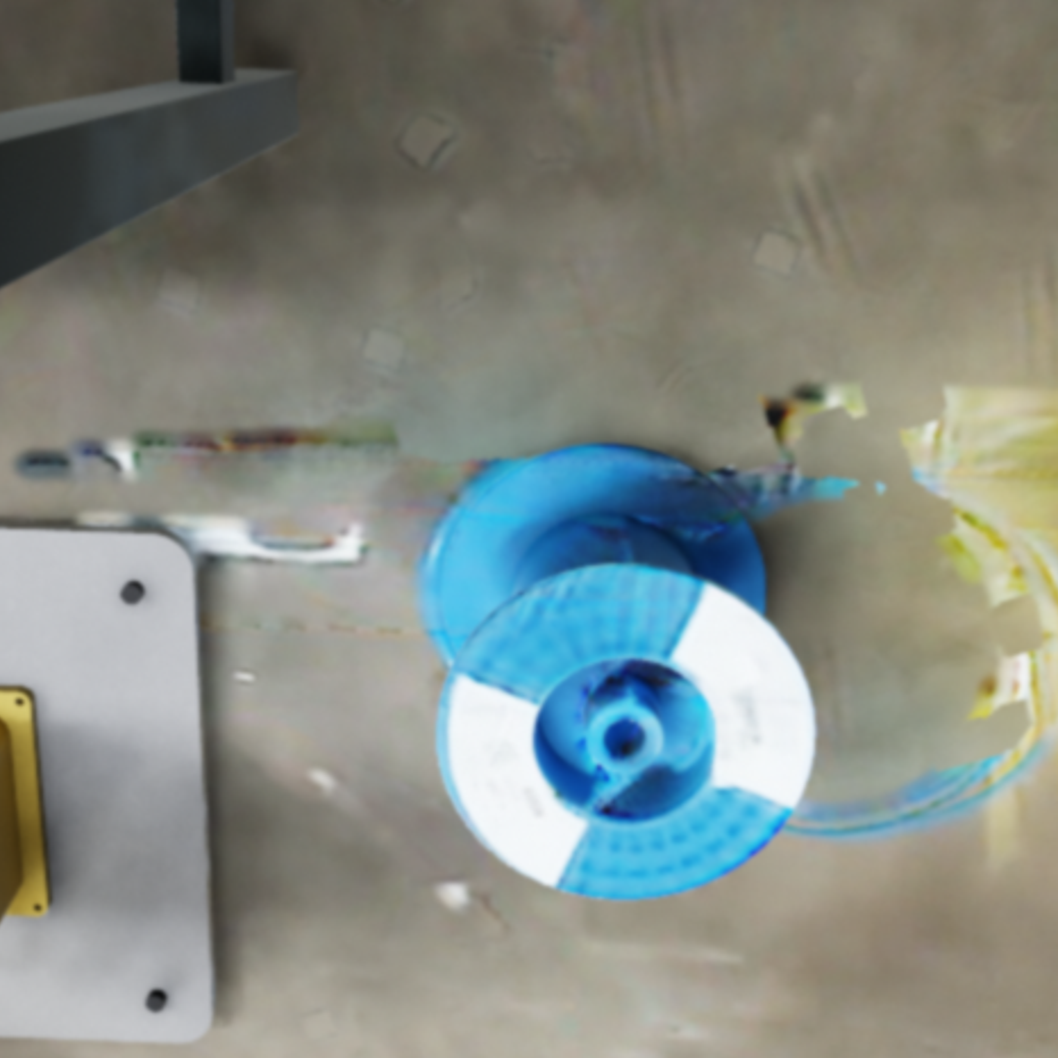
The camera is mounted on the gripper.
Prompt: Not the length, the width: how wide is the blue wire spool? (in mm)
Response: Roughly 207 mm

Prompt: Tell me the distance from the camera to the blue wire spool. (in mm)
Response: Roughly 917 mm

